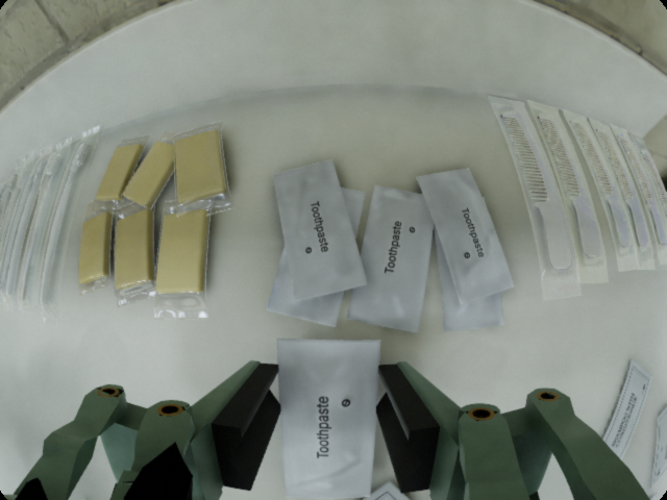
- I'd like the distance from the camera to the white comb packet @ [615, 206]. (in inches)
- 6.2 in.
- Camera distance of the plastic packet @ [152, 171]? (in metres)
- 0.177 m.
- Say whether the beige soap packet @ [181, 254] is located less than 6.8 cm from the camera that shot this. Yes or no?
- No.
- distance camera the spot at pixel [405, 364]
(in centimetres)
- 9.9 cm.
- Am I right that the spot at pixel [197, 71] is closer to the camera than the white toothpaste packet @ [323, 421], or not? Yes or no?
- No.
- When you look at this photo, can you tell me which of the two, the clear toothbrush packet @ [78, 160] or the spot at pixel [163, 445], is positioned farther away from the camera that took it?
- The clear toothbrush packet @ [78, 160].
